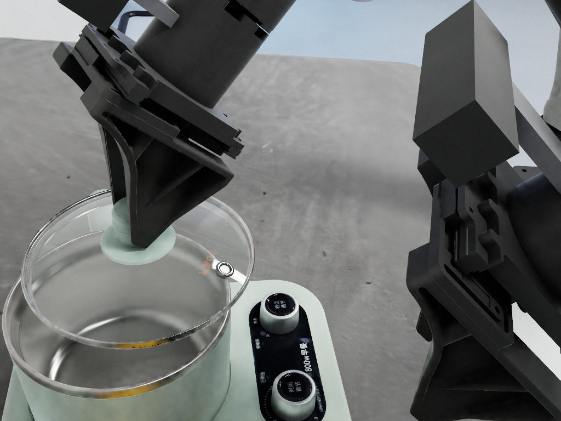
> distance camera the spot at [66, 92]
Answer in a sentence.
Seen from the camera, the spot at [66, 92] lies at a depth of 97.1cm.
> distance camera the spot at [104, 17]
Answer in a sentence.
Seen from the camera, the spot at [104, 17] lies at a depth of 29.5cm.
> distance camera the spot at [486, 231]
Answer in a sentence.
Seen from the camera, the spot at [486, 231] lies at a depth of 25.7cm.
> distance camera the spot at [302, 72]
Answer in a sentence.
Seen from the camera, the spot at [302, 72] lies at a depth of 105.4cm.
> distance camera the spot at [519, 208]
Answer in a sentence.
Seen from the camera, the spot at [519, 208] lies at a depth of 27.7cm.
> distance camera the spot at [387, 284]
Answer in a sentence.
Seen from the camera, the spot at [387, 284] lies at a depth of 69.1cm.
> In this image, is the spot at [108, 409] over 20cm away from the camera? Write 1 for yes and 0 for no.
1
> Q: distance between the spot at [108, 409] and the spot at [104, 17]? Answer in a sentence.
The segment joining the spot at [108, 409] and the spot at [104, 17] has a length of 24.8cm.
